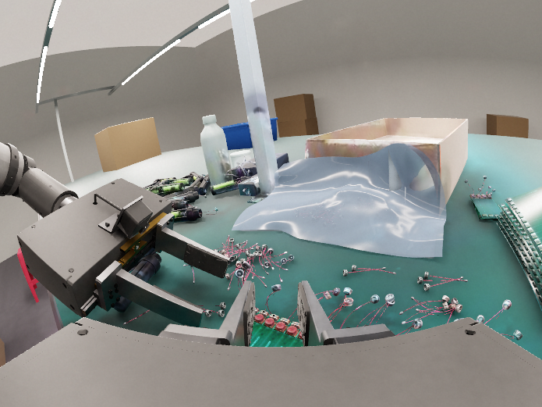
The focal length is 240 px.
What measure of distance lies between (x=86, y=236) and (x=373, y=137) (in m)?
0.743

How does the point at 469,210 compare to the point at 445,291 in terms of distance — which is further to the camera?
the point at 469,210

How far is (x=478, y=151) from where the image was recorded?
620mm

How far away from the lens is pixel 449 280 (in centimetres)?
18.8

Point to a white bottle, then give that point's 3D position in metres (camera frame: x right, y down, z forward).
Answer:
[216,147], at (-0.136, -0.139, 0.582)

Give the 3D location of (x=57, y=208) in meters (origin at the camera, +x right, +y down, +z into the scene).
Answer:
(-0.230, 0.007, 0.191)

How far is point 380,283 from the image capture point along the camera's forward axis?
0.220 meters

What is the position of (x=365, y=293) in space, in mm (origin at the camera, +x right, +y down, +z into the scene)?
(91, 87, 213)

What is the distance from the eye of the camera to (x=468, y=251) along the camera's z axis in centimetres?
22.1

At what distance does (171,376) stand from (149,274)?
0.871ft

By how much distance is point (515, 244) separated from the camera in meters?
0.182

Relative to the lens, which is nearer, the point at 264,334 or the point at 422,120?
the point at 264,334

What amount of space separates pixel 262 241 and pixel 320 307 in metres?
0.233

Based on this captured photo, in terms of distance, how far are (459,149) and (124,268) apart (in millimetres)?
587

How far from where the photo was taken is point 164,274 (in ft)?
0.977

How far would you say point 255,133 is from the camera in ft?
1.569

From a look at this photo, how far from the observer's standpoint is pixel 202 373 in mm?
53

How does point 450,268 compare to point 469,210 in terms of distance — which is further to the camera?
point 469,210

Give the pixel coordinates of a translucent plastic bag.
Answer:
(398, 212)
